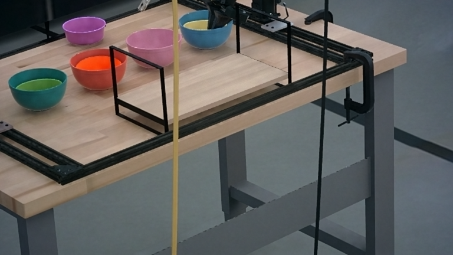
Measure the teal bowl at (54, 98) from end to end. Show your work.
Real size ~ 13.6 cm
Opposite edges: (10, 89), (65, 89)
Size in pixels = 65 - 10 = 55 px
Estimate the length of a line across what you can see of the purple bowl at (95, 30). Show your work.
Real size ~ 10.9 cm
Opposite edges: (64, 31), (104, 31)
Size in pixels = 104 - 64 = 40 px
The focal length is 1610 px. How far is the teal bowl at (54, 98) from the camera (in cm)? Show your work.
Depth = focal length * real size / size in pixels = 1610 * 13.6 / 55 = 398.1 cm
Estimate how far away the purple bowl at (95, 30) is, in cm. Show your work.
Depth = focal length * real size / size in pixels = 1610 * 10.9 / 40 = 438.7 cm
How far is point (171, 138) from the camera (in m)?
3.82
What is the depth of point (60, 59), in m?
4.32
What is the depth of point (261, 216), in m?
4.16
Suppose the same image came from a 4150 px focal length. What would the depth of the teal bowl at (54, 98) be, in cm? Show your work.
Depth = focal length * real size / size in pixels = 4150 * 13.6 / 55 = 1026.2 cm
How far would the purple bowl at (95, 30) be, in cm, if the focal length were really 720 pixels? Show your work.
Depth = focal length * real size / size in pixels = 720 * 10.9 / 40 = 196.2 cm
